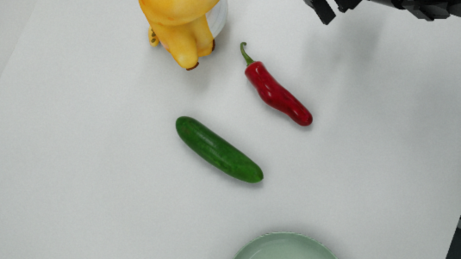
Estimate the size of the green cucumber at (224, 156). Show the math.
True size ≈ 16.5 cm
Edge pixels: (175, 121), (259, 182)
Size in pixels = √((259 - 175)² + (182 - 121)²) = 104 px
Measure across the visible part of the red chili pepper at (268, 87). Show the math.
True size ≈ 13.9 cm
Edge pixels: (246, 63), (304, 126)
Size in pixels = √((304 - 246)² + (126 - 63)²) = 86 px
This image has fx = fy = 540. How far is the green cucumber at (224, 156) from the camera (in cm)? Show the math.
Distance from the camera = focal length · true size / size in pixels = 540 · 16.5 / 104 = 85.7 cm
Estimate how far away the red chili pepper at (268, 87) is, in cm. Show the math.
Distance from the camera = focal length · true size / size in pixels = 540 · 13.9 / 86 = 87.3 cm
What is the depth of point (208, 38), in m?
0.865
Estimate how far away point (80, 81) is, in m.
0.963
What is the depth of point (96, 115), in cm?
94.5
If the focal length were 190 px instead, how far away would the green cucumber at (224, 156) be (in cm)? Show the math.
Distance from the camera = focal length · true size / size in pixels = 190 · 16.5 / 104 = 30.1 cm
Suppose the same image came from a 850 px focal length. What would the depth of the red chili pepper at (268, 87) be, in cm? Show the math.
Distance from the camera = focal length · true size / size in pixels = 850 · 13.9 / 86 = 137.4 cm
